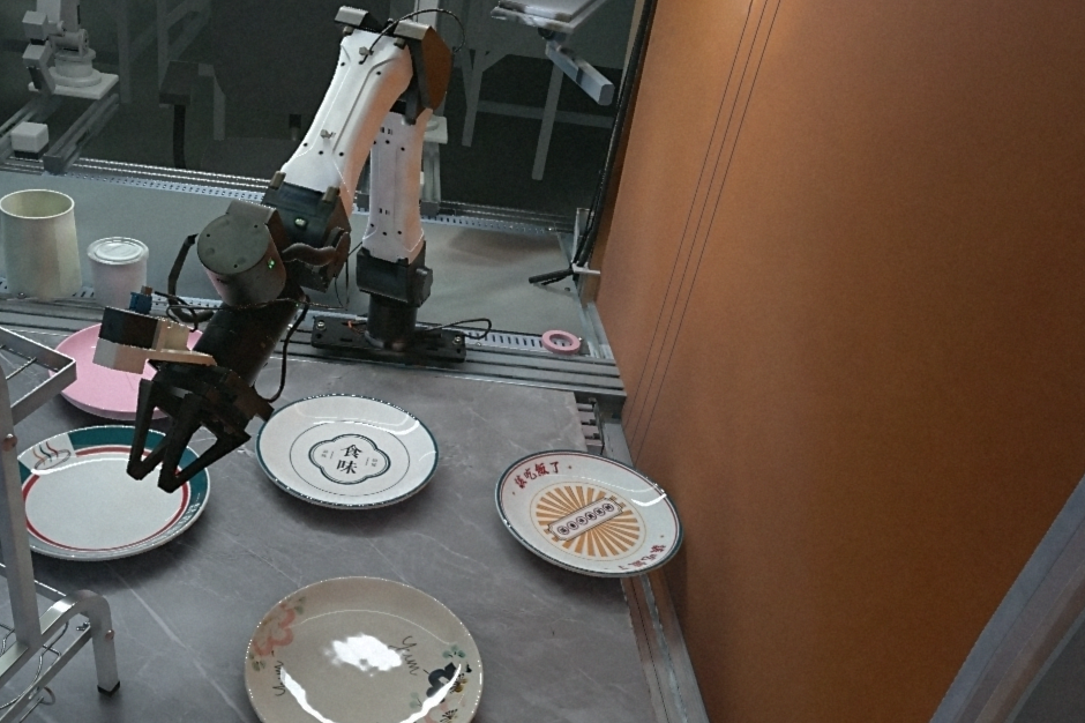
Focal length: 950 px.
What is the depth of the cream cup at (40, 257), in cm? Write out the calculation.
Real size ≈ 15.0 cm
Edge pixels: (34, 189), (45, 301)
Apparent size = √((45 − 34)² + (301 − 189)²) = 113 px
Depth = focal length × real size / apparent size = 950 × 15.0 / 113 = 126.1 cm
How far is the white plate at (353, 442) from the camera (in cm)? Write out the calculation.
Real size ≈ 19.8 cm
Edge pixels: (255, 451), (438, 451)
Apparent size = 438 − 255 = 183 px
Depth = focal length × real size / apparent size = 950 × 19.8 / 183 = 102.8 cm
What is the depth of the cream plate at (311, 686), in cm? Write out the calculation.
Real size ≈ 19.8 cm
Edge pixels: (243, 673), (483, 673)
Apparent size = 483 − 243 = 240 px
Depth = focal length × real size / apparent size = 950 × 19.8 / 240 = 78.4 cm
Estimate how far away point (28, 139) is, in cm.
161.6
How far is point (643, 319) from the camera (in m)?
1.218
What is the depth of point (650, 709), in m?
0.826
